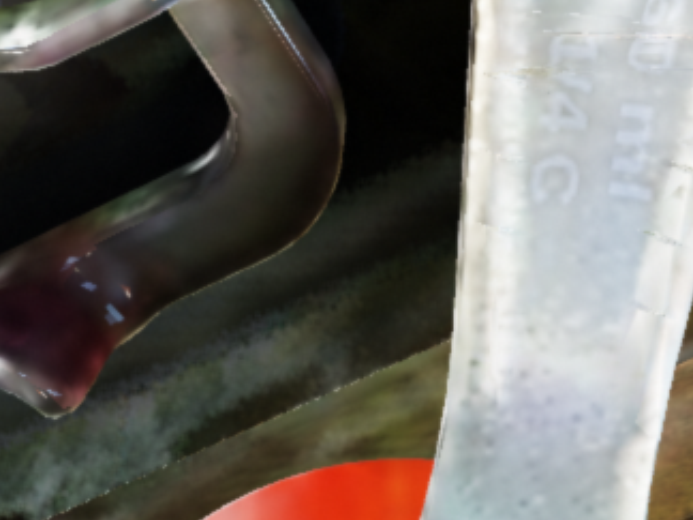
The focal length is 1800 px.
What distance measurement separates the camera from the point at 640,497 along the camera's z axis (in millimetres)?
96

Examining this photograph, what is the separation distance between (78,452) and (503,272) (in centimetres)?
28.8

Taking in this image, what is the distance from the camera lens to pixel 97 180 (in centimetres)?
33.5

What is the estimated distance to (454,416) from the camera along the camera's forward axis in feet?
0.310

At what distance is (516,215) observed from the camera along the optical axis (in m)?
0.093

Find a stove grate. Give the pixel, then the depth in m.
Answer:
[229, 200], 0.304 m

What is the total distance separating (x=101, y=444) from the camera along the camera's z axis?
1.216ft

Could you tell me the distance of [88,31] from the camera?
0.840 feet

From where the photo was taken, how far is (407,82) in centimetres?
32.3

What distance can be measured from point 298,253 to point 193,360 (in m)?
0.033

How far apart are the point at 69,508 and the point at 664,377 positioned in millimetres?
299

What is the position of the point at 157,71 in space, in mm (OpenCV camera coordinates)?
(-34, -34, 322)

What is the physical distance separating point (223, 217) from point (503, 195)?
216 millimetres

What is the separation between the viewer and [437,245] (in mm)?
343

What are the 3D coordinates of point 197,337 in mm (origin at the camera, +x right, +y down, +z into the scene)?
(-29, 15, 355)
